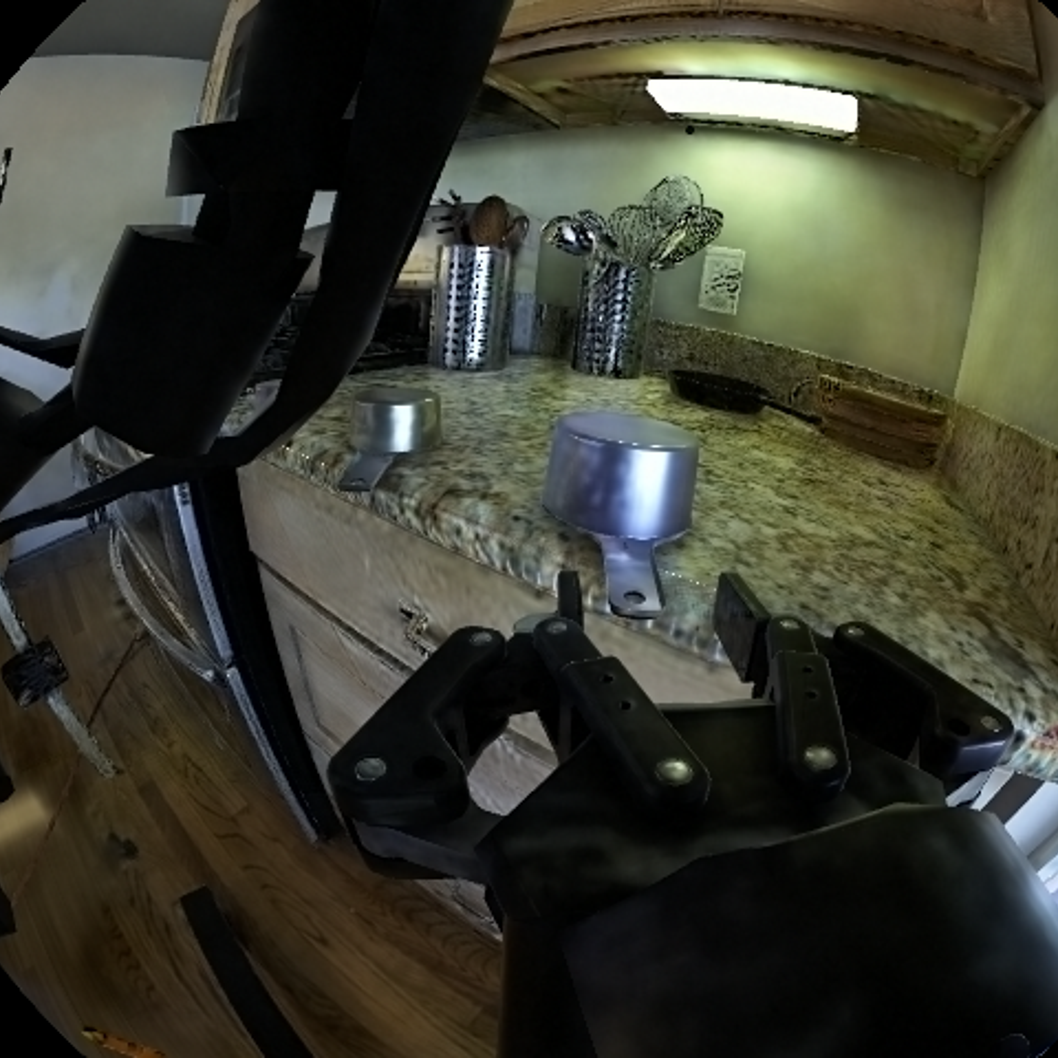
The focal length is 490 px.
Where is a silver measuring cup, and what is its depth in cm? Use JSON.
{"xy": [607, 457], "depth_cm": 22.6}
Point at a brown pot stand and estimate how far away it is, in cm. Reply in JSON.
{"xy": [915, 428], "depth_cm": 48.8}
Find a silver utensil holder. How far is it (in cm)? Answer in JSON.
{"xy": [497, 347], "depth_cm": 65.4}
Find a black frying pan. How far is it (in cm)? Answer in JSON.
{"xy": [761, 397], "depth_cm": 58.0}
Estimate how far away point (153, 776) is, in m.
0.809
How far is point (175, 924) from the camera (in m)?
0.525
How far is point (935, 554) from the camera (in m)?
0.276
